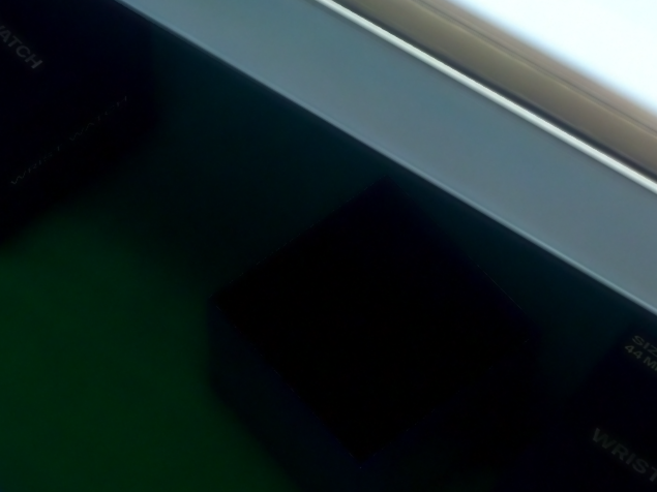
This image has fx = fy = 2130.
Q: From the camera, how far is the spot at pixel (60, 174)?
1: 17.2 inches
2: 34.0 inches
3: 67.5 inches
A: 2: 34.0 inches
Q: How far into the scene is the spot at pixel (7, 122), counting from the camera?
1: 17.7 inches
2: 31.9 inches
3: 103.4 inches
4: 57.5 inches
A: 2: 31.9 inches
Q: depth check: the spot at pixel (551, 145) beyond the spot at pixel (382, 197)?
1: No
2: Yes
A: 1: No
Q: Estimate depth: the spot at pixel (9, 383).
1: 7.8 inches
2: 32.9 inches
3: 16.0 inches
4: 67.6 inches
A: 2: 32.9 inches
